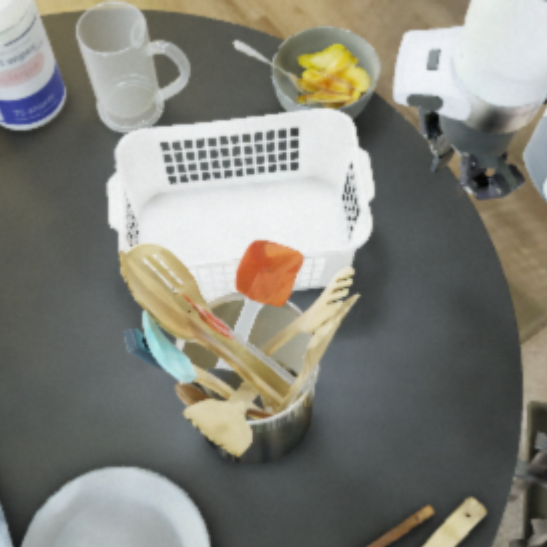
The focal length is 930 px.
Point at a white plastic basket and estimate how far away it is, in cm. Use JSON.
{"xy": [299, 203], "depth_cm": 117.1}
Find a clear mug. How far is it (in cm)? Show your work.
Pixel: (127, 41)
Edge pixels: (88, 75), (180, 49)
Apparent span = √((180 - 88)² + (75 - 49)²) = 96 px
Physical span ≈ 12.0 cm
Distance from the camera = focal length × physical span / apparent span = 930 × 12.0 / 96 = 116.2 cm
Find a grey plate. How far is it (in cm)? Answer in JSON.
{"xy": [115, 535], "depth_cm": 99.5}
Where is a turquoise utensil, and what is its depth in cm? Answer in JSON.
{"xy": [181, 369], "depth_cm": 84.3}
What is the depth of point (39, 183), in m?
1.206
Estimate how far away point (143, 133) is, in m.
1.095
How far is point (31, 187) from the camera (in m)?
1.203
